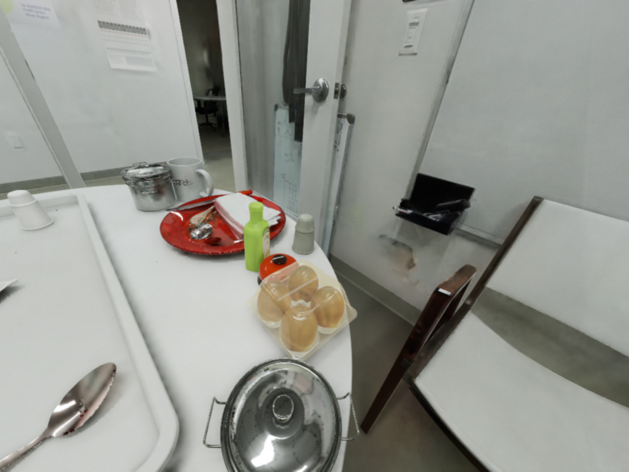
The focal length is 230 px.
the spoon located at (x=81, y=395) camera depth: 21 centimeters
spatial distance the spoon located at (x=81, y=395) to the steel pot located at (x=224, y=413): 15 centimeters
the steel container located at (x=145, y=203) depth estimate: 51 centimeters
